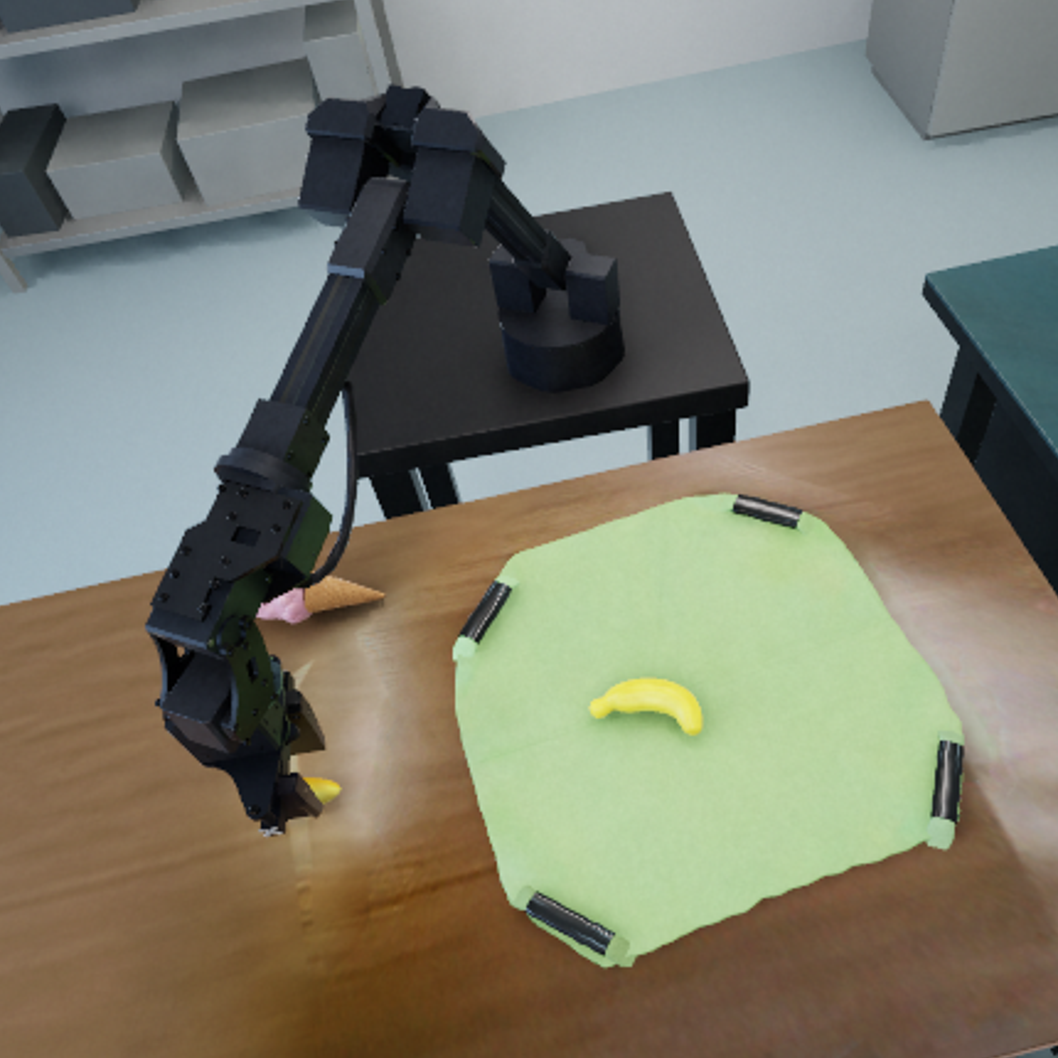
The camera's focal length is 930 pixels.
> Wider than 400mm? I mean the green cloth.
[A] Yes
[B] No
[B]
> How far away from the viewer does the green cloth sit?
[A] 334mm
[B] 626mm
[B]
